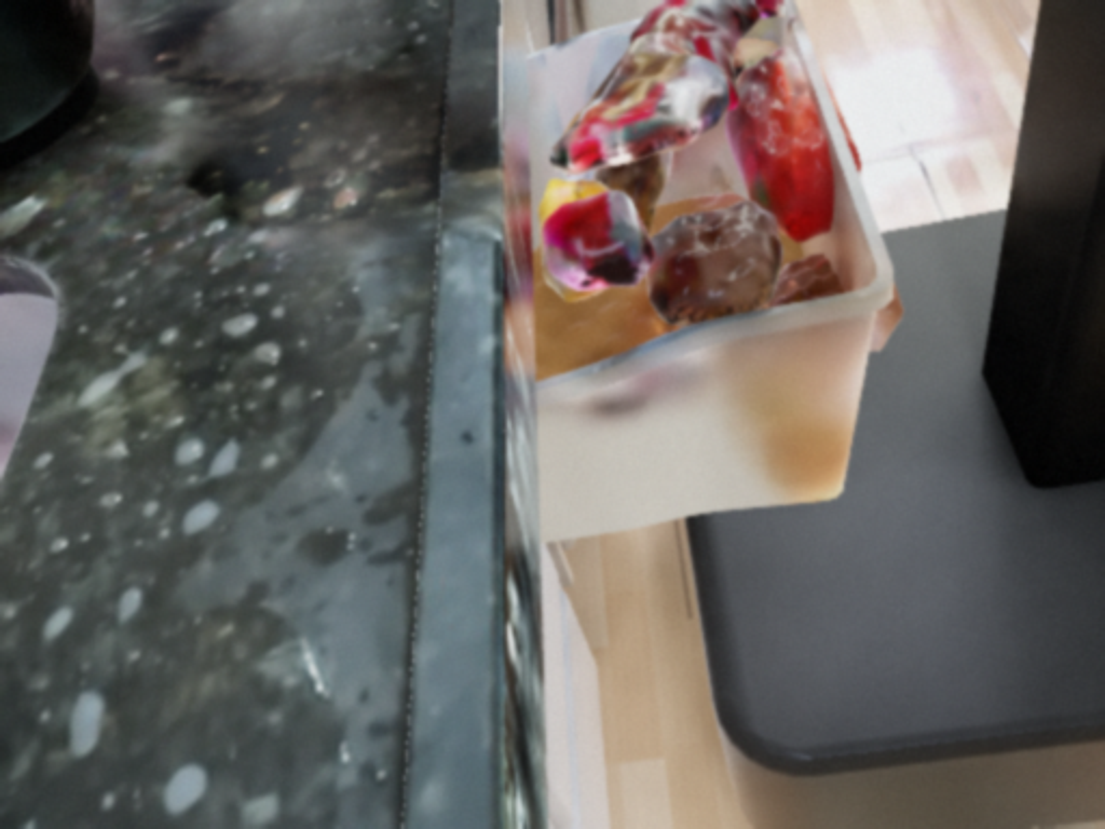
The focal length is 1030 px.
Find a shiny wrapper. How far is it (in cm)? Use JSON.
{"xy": [667, 117], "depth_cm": 40.1}
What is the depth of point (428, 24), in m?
0.398
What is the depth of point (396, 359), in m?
0.287
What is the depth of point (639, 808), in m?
1.117
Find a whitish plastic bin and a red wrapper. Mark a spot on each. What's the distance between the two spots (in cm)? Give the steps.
Whitish plastic bin: at (687, 437), depth ≈ 47.5 cm
Red wrapper: at (775, 156), depth ≈ 47.3 cm
Gap across the image ≈ 13.5 cm
Depth gap = 47.5 − 47.3 = 0.2 cm
Straight-line distance = √(gap across the image² + depth gap²) = √(13.5² + 0.2²) = 13.5 cm
